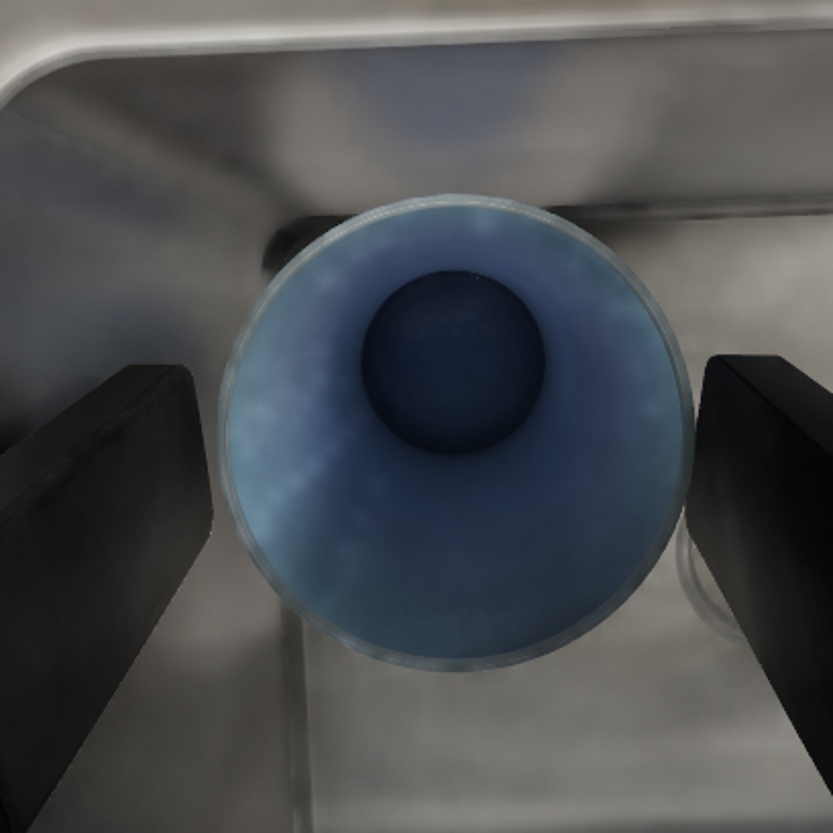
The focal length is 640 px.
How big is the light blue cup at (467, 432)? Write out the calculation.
True span ≈ 4.9 cm
Edges: (215, 432), (694, 432)
Span in the image = 694 - 215 = 479 px
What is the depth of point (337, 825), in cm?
13.5
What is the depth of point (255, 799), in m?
0.116
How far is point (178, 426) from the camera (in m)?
0.067
